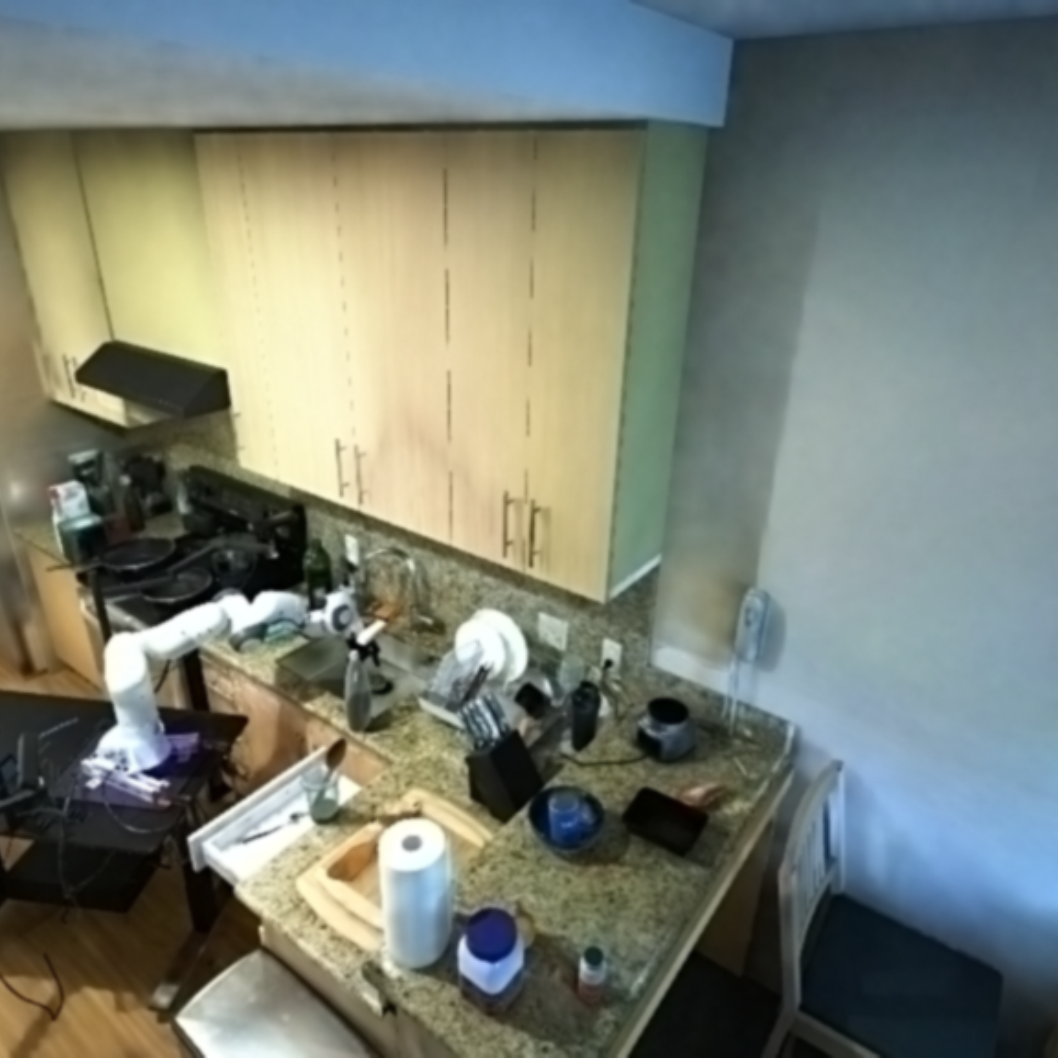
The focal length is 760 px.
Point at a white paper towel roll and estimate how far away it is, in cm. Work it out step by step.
Position in the image: (425, 908)
Edges: (413, 819), (420, 967)
Apparent size = √((420 − 413)² + (967 − 819)²) = 148 px
Physical size ≈ 30.9 cm
Depth = focal length × physical size ÷ apparent size = 760 × 30.9 ÷ 148 = 158.7 cm
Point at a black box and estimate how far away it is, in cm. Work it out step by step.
Position in the image: (649, 814)
Edges: (629, 804), (698, 837)
Apparent size = √((698 − 629)² + (837 − 804)²) = 76 px
Physical size ≈ 18.4 cm
Depth = focal length × physical size ÷ apparent size = 760 × 18.4 ÷ 76 = 184.0 cm
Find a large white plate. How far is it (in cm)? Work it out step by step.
Position in the image: (511, 658)
Edges: (490, 610), (517, 678)
Apparent size = √((517 − 490)² + (678 − 610)²) = 73 px
Physical size ≈ 24.8 cm
Depth = focal length × physical size ÷ apparent size = 760 × 24.8 ÷ 73 = 258.2 cm
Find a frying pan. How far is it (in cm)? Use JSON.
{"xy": [153, 551], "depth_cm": 339.3}
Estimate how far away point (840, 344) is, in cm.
175.8
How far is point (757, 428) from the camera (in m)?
1.943
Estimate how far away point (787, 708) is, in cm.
216.0
